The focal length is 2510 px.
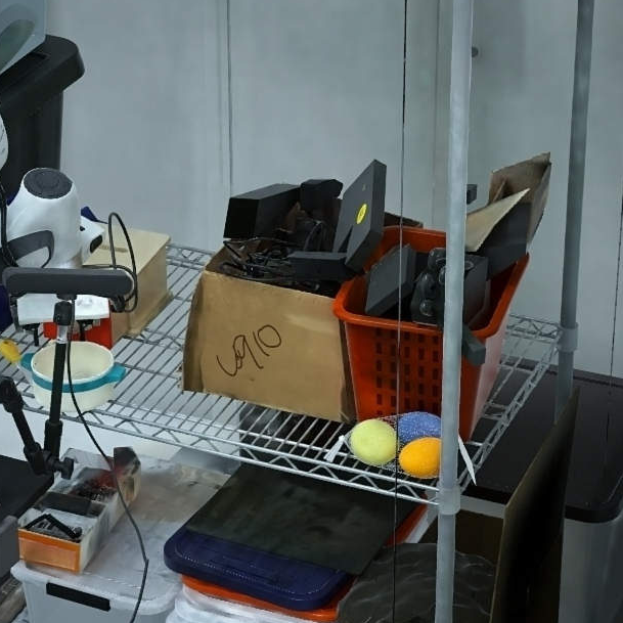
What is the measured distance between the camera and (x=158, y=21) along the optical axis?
4666 mm

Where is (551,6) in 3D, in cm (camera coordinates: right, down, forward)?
(41.8, -53.0, 436.4)

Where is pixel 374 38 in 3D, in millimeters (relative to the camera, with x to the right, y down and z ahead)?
(114, -492, 4518)

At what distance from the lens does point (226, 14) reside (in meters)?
4.604

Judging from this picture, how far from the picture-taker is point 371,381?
11.981 feet

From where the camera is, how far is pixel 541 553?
4055 mm

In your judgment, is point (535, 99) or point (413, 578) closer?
point (413, 578)

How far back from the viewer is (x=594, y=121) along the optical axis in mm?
4436

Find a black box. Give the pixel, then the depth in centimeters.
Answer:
[263, 222], 379.0 centimeters

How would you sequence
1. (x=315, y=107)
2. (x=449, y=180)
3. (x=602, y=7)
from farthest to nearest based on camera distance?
(x=315, y=107) > (x=602, y=7) > (x=449, y=180)

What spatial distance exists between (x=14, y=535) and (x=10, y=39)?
998mm

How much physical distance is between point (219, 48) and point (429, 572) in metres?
1.160

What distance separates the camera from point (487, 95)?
4.490 m

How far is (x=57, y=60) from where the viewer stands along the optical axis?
416.1 cm

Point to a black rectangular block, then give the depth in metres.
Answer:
[327,271], 3.660 metres

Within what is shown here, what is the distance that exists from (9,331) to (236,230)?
1.484 m

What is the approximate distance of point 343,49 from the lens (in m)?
4.552

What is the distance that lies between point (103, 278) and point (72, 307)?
0.200 feet
